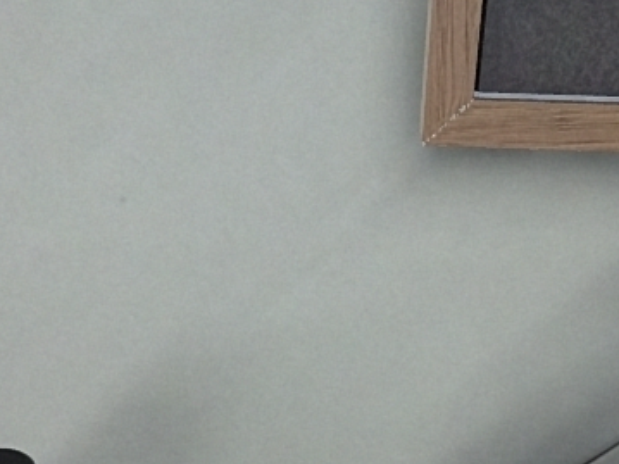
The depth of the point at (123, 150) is 224 millimeters.
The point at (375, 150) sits 219 millimeters from the camera.
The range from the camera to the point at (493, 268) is 224 millimeters.
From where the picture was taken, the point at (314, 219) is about 225 millimeters away.
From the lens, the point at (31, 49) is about 219 millimeters away.
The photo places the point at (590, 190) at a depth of 217 millimeters.
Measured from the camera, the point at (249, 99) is 218 millimeters away.
